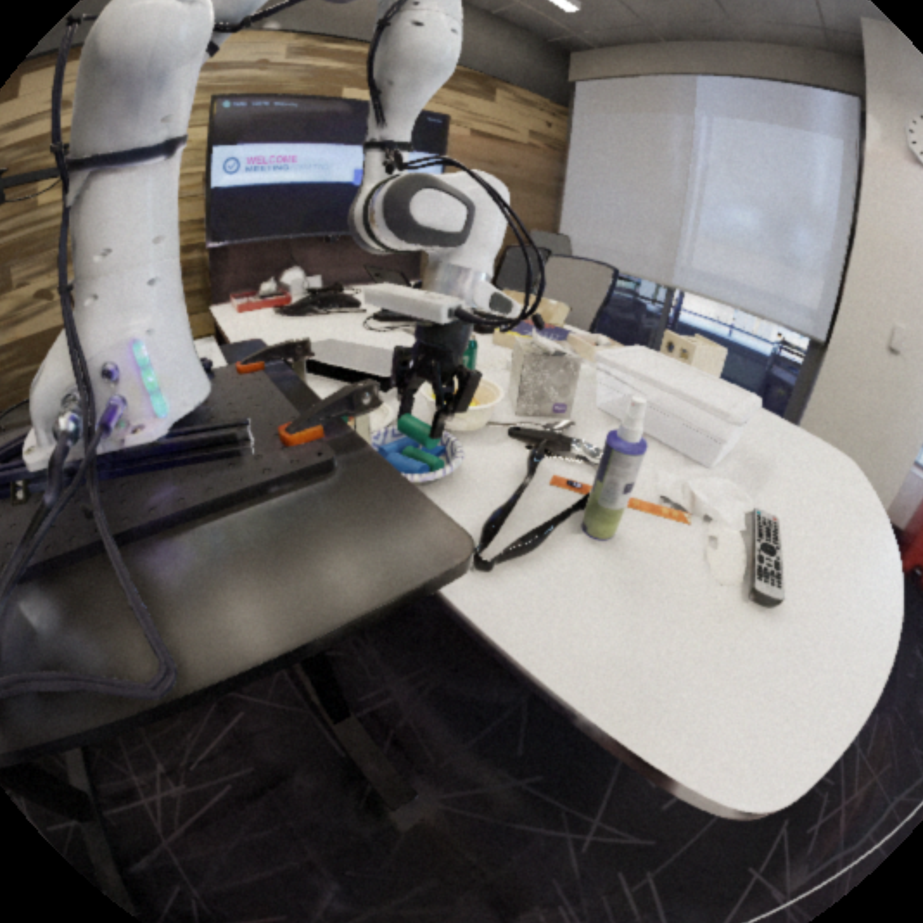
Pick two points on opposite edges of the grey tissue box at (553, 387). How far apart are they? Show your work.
Real size ≈ 15.3 cm
Edges: (550, 418), (558, 340)
Apparent size = √((558 - 550)² + (418 - 340)²) = 78 px
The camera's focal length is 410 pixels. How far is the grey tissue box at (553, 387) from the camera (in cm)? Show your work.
Distance = focal length · real size / apparent size = 410 · 15.3 / 78 = 80.4 cm
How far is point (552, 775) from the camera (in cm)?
76.2
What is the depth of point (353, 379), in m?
0.844
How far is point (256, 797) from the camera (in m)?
0.600
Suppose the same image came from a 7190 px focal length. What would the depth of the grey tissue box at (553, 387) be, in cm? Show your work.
Distance = focal length · real size / apparent size = 7190 · 15.3 / 78 = 1410.3 cm
